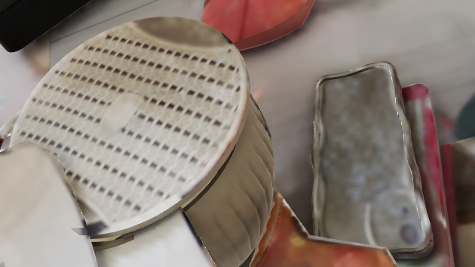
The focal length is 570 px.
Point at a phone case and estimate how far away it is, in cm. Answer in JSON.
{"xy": [357, 102], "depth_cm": 48.5}
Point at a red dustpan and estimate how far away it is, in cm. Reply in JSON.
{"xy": [258, 7], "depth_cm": 62.1}
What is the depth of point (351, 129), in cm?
47.2
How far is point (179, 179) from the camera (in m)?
0.346
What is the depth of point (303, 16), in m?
0.574
